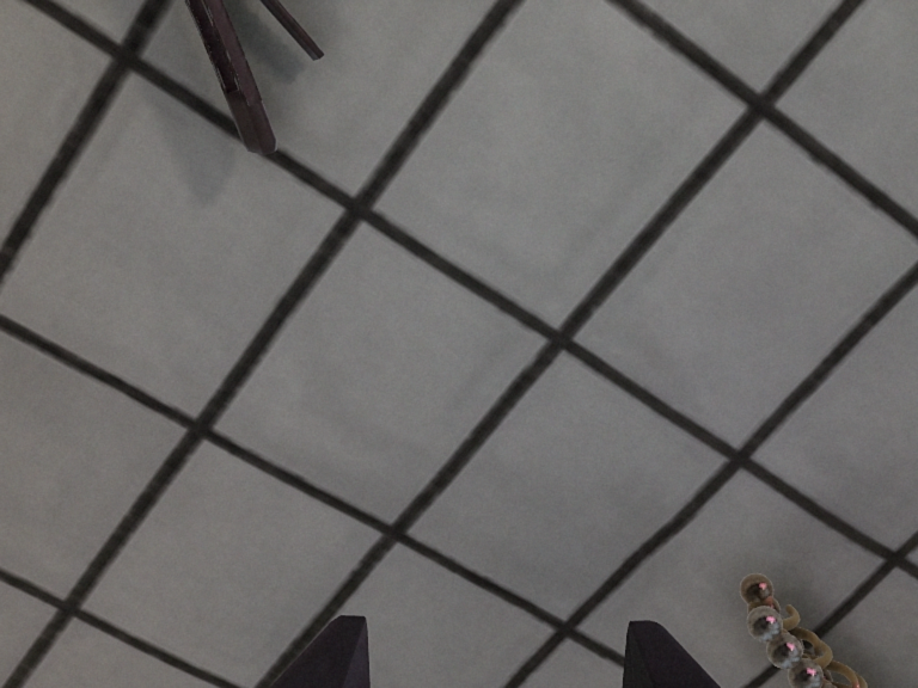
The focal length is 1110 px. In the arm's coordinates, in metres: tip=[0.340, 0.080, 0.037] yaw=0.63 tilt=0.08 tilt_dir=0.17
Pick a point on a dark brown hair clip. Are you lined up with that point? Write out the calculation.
Dark brown hair clip: pixel (237, 83)
Going straight down, the gripper lands at: (464, 332)
Offset right in the image ≈ -0.030 m
Offset up in the image ≈ 0.043 m
Image right, in the arm's axes = (cos(yaw), sin(yaw)) = (cos(0.63), sin(0.63)) = (0.808, 0.589)
Image up, in the arm's axes = (-sin(yaw), cos(yaw)) = (-0.589, 0.808)
Move = offset right × image right + offset up × image up = -0.030 × (0.808, 0.589) + 0.043 × (-0.589, 0.808) = (-0.050, 0.017) m
Target = tip + move = (0.340, 0.080) + (-0.050, 0.017) = (0.290, 0.097) m
Distance to move = √((-0.050)² + 0.017²) = 0.053 m
Lined up (within 0.02 m)? 0.053 ≥ 0.02, so no
